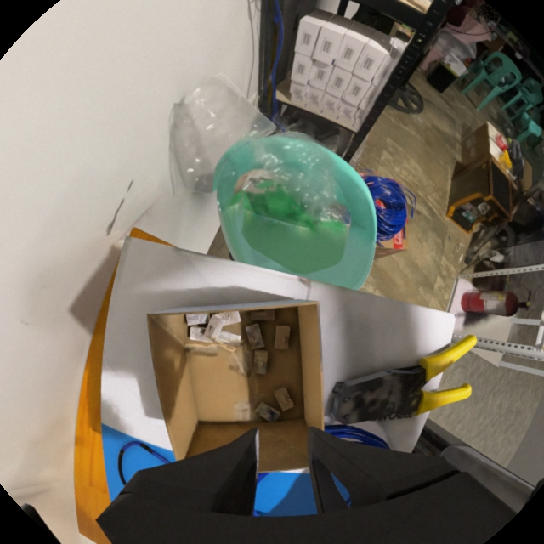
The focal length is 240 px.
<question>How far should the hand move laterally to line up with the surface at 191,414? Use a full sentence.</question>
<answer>The side offset from the fingertips to the surface at 191,414 works out to 8.3 cm to the left.</answer>
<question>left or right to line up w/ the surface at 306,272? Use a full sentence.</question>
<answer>Measured against the claw, the surface at 306,272 lies right.</answer>
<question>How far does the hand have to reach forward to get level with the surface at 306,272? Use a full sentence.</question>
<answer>Projected onto the approach axis, the distance from the fingertips to the surface at 306,272 comes to 39.8 cm.</answer>
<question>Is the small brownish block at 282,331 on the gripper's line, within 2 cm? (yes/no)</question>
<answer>no</answer>
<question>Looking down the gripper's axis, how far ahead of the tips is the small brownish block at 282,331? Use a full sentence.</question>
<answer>Along the tool axis, the small brownish block at 282,331 sits beyond the tool tip by 11.2 cm.</answer>
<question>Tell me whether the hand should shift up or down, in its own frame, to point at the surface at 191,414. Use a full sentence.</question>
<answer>In gripper coordinates, the vertical direction toward the surface at 191,414 is down.</answer>
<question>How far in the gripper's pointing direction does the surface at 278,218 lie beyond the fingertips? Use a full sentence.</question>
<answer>Depth-wise, along the approach, the surface at 278,218 lies in front of the fingers by 38.6 cm.</answer>
